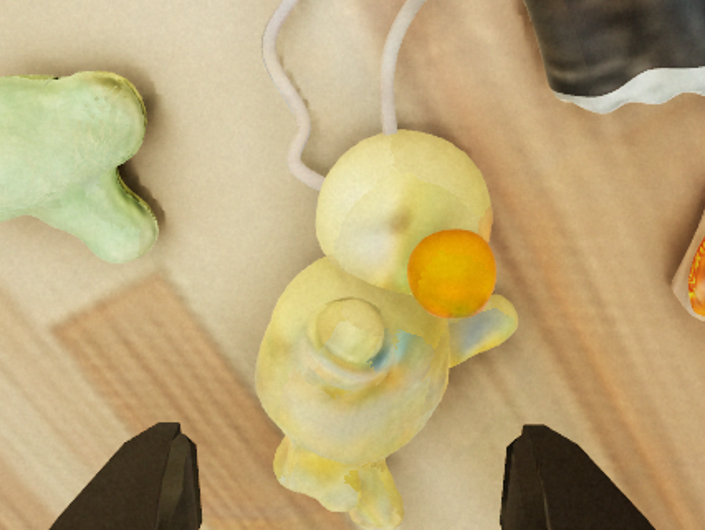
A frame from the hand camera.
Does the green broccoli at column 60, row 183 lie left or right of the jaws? Left.
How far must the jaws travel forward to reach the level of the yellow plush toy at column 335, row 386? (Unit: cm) 0.9 centimetres.
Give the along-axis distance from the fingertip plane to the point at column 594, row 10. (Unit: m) 0.015 metres.
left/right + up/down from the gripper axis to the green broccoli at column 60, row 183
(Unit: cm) 4.8 centimetres left / 4.1 centimetres up.
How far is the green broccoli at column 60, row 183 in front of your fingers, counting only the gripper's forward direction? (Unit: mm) 21 millimetres.
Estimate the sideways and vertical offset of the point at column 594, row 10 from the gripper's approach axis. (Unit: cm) 3.5 centimetres right / 7.0 centimetres up.
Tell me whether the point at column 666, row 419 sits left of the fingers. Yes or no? No.
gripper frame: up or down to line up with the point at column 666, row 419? Down.
